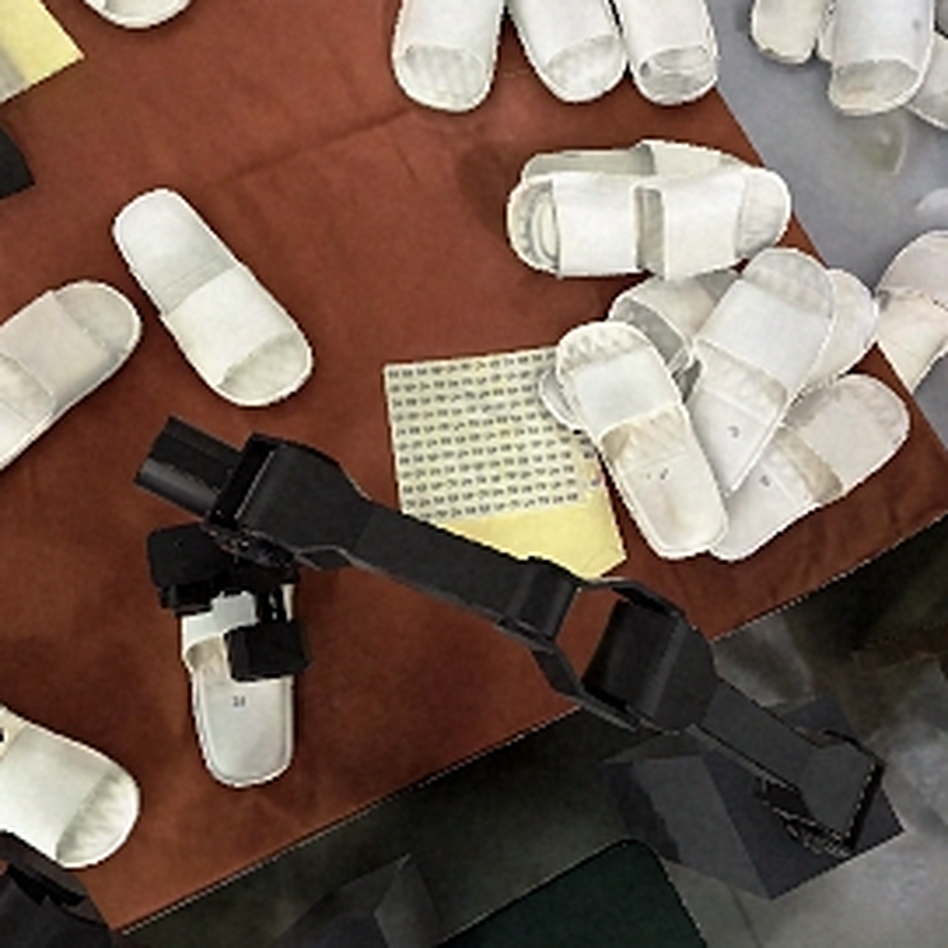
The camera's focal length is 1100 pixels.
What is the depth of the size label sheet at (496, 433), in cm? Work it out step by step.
True size ≈ 16.4 cm
Edges: (395, 447), (566, 425)
Apparent size = sqrt((566 - 395)^2 + (447 - 425)^2) = 172 px
Distance = focal length * true size / apparent size = 1100 * 16.4 / 172 = 104.9 cm
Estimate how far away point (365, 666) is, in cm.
99.2
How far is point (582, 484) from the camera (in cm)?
104.0
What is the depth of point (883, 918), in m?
1.722
